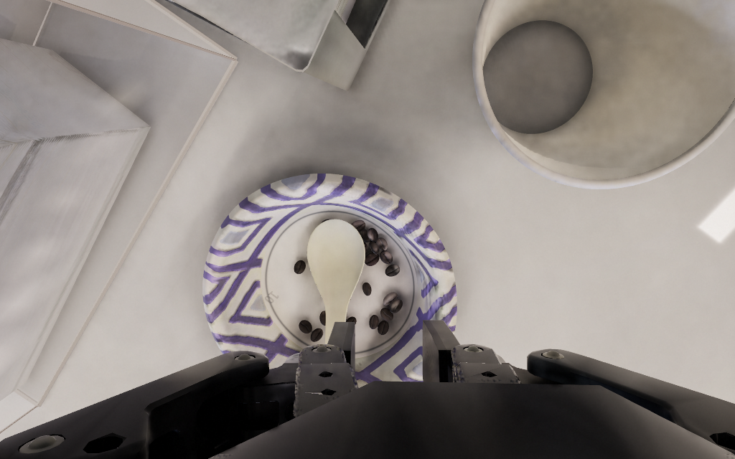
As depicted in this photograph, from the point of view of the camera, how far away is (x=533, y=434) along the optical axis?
26mm

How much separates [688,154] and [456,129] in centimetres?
13.3

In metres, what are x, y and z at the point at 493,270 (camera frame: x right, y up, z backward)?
(0.078, -0.025, -0.282)

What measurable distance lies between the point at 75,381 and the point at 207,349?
0.111 metres

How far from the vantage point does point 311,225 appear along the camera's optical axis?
287 millimetres

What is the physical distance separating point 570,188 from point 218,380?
0.760ft

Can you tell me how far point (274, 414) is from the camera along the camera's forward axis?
0.112m

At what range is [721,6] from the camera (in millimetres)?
149

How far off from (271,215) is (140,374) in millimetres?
171

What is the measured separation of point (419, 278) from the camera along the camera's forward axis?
0.278 meters

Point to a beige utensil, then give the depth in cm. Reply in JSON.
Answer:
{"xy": [333, 239], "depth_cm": 28.2}

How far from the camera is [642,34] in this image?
7.60 inches

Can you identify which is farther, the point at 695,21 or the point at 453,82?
the point at 453,82

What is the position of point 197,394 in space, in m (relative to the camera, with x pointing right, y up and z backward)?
(-0.036, -0.035, -0.095)

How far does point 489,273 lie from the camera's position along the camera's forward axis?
0.927 ft

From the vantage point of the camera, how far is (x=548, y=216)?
27.0 centimetres

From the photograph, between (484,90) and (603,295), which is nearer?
(484,90)

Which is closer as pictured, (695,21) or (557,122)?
(695,21)
